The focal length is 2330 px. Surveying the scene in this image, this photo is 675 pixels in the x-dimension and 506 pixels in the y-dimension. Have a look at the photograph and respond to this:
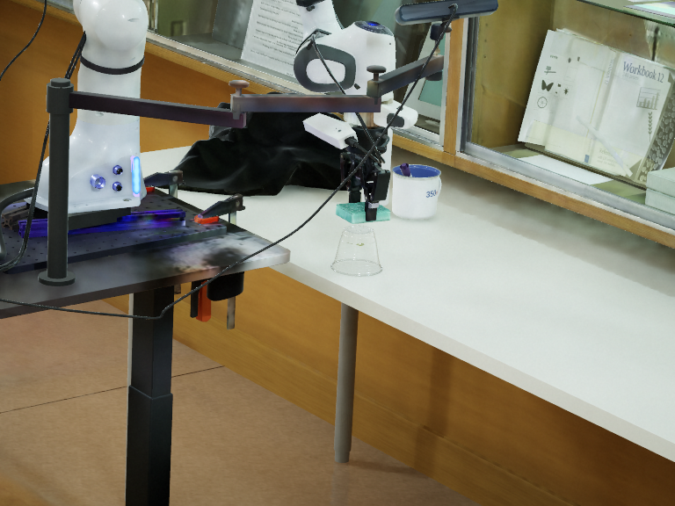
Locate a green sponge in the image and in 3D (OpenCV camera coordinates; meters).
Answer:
(347, 209), at (0.018, -0.079, 4.209)

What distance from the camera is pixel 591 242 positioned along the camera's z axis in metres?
4.487

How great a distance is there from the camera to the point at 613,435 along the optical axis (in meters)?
4.826

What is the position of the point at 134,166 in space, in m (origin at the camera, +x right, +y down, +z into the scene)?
(-0.359, -0.153, 4.117)

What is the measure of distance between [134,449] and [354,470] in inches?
41.21

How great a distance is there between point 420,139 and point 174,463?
1075 mm

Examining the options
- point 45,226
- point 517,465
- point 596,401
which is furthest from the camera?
point 517,465

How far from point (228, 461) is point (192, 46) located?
959mm

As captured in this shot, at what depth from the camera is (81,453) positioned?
17.594 ft

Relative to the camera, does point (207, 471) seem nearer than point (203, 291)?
No

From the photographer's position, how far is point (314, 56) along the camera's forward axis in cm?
410.0

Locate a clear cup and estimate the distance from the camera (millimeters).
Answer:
(362, 241), 4212 millimeters

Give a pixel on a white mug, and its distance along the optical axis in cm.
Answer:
[417,205], 455.2 cm

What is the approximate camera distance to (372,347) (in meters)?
5.463

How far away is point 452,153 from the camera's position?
15.299 ft

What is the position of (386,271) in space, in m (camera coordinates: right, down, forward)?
(0.089, 0.033, 4.256)

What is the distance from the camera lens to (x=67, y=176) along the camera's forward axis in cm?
382.4

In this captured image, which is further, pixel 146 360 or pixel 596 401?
pixel 146 360

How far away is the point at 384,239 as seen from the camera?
443.9 cm

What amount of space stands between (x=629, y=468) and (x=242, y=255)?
1149mm
